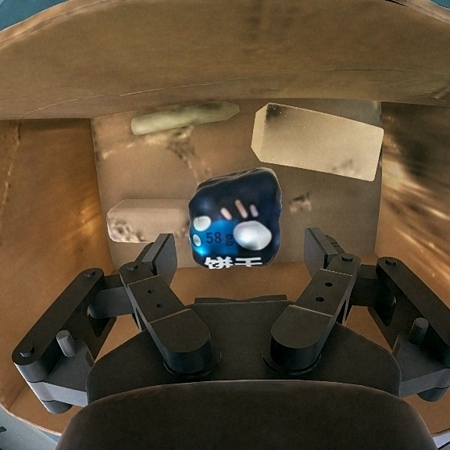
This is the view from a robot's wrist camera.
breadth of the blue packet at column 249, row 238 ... 5.4 cm
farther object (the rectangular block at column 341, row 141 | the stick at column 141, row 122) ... the stick
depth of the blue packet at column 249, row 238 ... 16.1 cm
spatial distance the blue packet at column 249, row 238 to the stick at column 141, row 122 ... 10.3 cm
